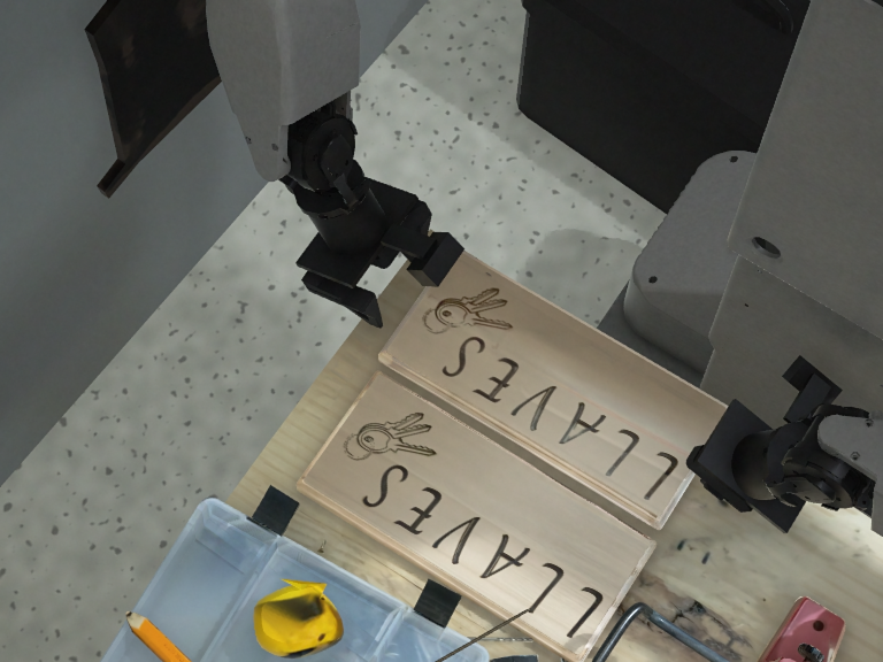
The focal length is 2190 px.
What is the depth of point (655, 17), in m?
2.62
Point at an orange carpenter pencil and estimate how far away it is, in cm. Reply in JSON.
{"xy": [156, 638], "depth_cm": 182.5}
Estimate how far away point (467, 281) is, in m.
1.99
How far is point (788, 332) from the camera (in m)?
1.92
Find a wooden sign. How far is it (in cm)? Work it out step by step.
Position in the image: (594, 397)
Endpoints: (517, 445), (590, 325)
Span in pixels = √((590 − 517)² + (445 − 325)²) = 140 px
Real span ≈ 13.0 cm
Distance from the camera = focal length × real span ÷ span in pixels = 2190 × 13.0 ÷ 140 = 203.4 cm
